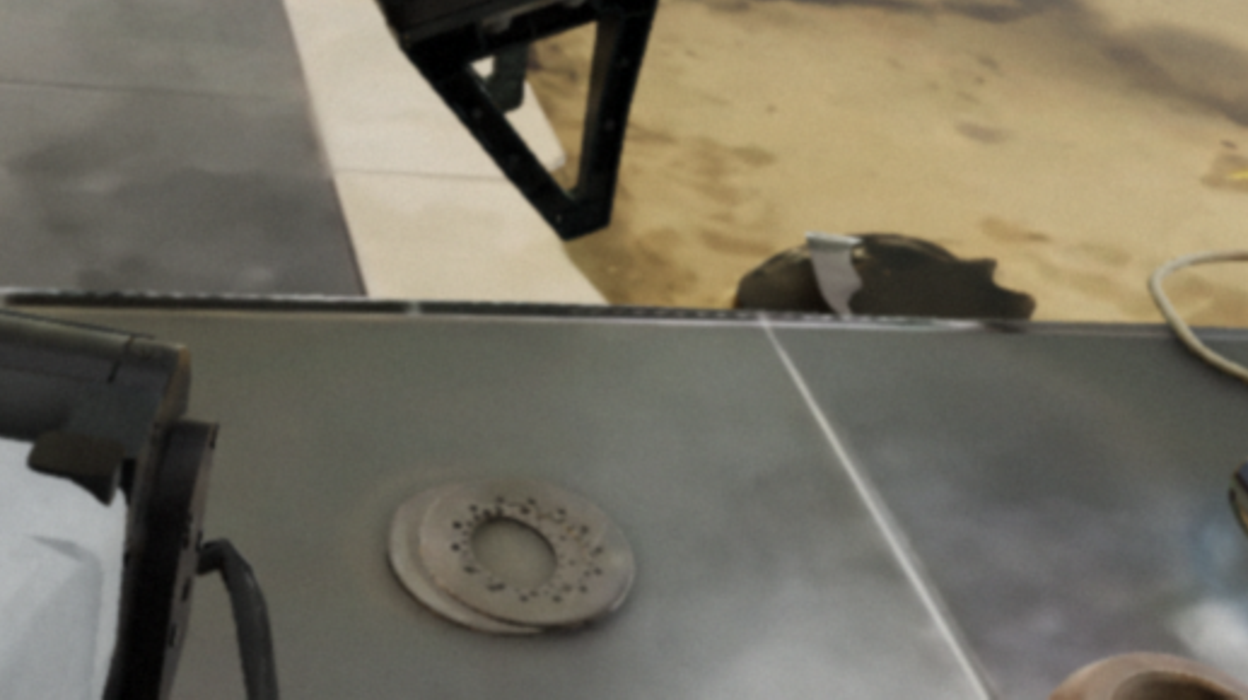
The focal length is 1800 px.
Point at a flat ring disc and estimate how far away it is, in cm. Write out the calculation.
Position in the image: (447, 532)
Edges: (420, 527), (631, 580)
Span in pixels = sqrt((631 - 420)^2 + (580 - 527)^2) = 218 px
True span: about 9.5 cm
Distance from the camera = focal length * true span / span in pixels = 1800 * 9.5 / 218 = 78.4 cm
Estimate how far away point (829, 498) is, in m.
0.883
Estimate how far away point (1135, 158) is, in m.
1.732
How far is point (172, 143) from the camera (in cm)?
122.2
